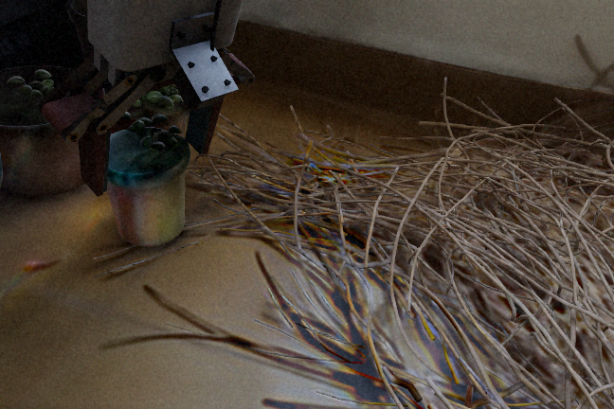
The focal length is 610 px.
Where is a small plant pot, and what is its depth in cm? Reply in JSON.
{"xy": [147, 184], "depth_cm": 41.9}
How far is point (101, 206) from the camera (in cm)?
49.7
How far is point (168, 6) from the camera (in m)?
0.322
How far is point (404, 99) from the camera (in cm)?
68.5
